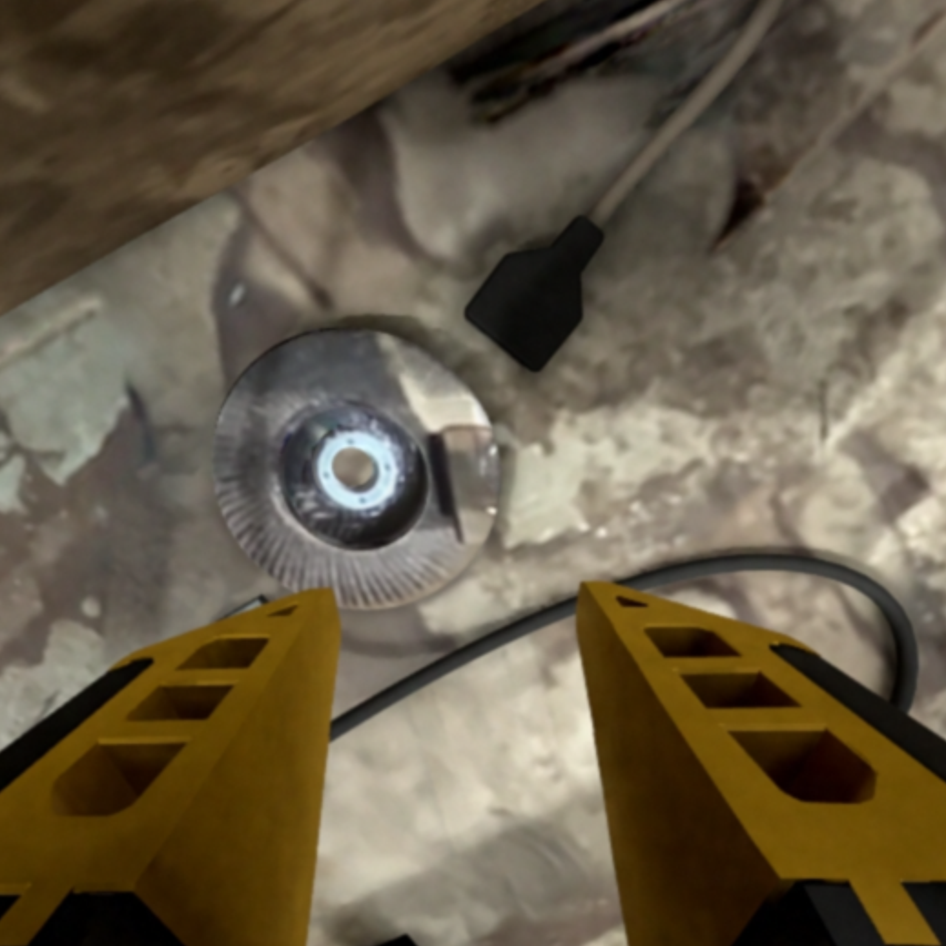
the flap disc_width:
107 millimeters
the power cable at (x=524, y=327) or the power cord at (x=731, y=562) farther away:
The power cord
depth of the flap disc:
172 millimeters
